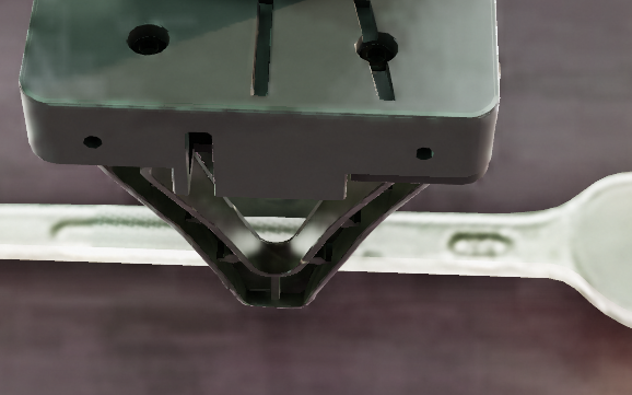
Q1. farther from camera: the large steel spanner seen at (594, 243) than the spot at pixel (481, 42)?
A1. Yep

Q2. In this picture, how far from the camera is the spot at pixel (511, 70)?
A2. 400 mm

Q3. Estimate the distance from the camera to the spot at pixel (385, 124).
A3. 235 mm

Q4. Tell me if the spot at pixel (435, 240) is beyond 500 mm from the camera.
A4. Nope

